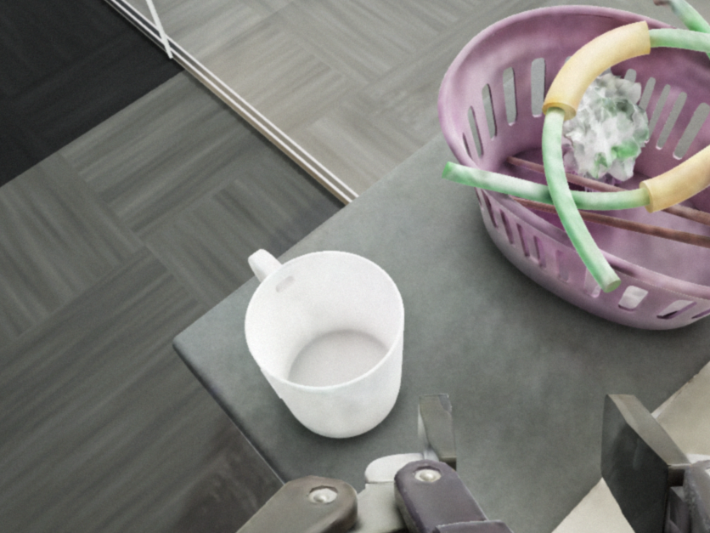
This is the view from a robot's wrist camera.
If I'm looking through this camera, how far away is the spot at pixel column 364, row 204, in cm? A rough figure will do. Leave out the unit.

45

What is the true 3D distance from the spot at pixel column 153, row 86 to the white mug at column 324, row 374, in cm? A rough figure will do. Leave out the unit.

113

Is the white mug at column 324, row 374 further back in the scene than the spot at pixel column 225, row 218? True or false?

false

